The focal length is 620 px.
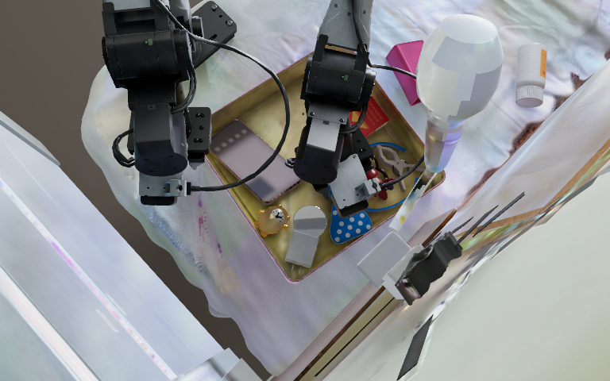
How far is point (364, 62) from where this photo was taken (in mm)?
736

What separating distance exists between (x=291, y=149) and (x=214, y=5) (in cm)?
27.4

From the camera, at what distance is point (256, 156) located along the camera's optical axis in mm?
992

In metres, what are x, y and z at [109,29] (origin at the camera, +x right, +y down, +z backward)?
(-0.196, -0.161, -0.617)

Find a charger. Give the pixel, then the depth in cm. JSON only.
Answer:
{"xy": [311, 228], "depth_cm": 96.9}

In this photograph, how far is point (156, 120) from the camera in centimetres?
64.5

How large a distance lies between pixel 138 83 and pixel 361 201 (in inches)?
13.41

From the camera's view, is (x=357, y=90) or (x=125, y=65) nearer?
(x=125, y=65)

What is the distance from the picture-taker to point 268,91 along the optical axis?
101.1cm

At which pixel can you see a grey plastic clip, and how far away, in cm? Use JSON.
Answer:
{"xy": [396, 168], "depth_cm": 99.0}

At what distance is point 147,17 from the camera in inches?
25.63

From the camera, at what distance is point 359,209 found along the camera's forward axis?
0.852 m

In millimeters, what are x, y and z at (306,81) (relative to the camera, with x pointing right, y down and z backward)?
(2, -135, -761)

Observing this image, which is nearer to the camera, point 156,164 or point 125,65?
point 125,65

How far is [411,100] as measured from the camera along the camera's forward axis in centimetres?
102.0

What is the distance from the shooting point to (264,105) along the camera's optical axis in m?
1.023

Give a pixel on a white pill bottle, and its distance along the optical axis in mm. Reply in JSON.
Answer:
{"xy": [526, 74], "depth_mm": 1013}

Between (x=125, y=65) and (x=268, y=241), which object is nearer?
(x=125, y=65)

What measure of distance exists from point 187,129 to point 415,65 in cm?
42.6

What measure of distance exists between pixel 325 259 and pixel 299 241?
2.19 inches
